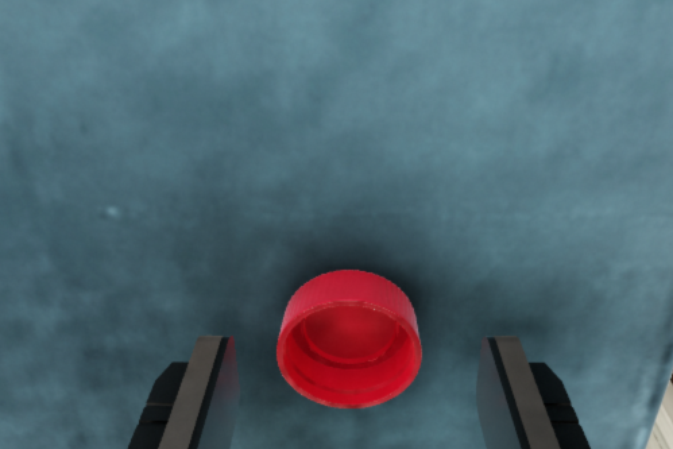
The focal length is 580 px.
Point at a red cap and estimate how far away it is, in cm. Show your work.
Position in the image: (351, 314)
Edge pixels: (277, 339), (419, 339)
Apparent size = 419 − 277 = 142 px
True size ≈ 3.1 cm
Distance = focal length × true size / apparent size = 580 × 3.1 / 142 = 12.7 cm
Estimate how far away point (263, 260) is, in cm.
13.5
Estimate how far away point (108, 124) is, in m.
0.12
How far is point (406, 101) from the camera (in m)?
0.12
